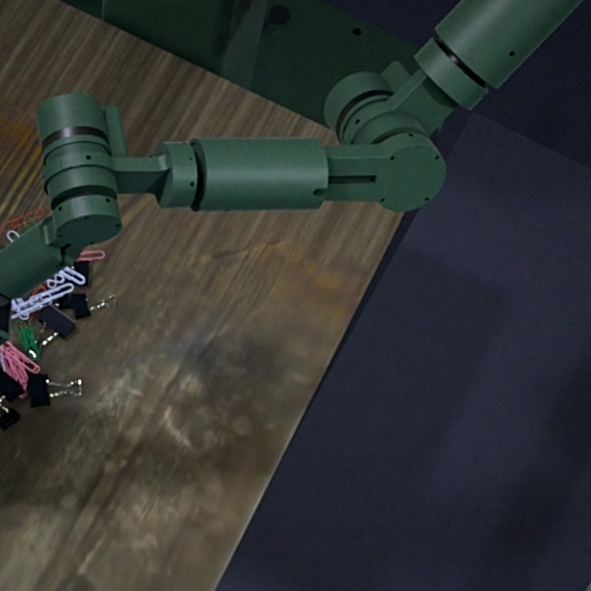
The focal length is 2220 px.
(1) From the camera's point of view, is the spot at (528, 440) or the spot at (286, 204) farther away? Answer in JSON.
Solution: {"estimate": "spot at (528, 440)"}
(2) What depth would a depth sensor at the camera report for the spot at (568, 319) in meters? Round it. Answer in JSON.
Solution: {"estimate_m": 2.6}
(3) Please report the distance between the lens and the spot at (434, 374). Report lengths in meters. Round it. Answer in JSON.
Solution: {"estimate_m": 2.6}
(4) How far apart are the spot at (477, 540) and the spot at (581, 419) in real space, point to point in meters? Round it. Answer in JSON.
Solution: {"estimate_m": 0.2}
(5) What distance is the spot at (477, 540) from the camera at in meters? Round it. Answer in JSON.
Solution: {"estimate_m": 2.5}
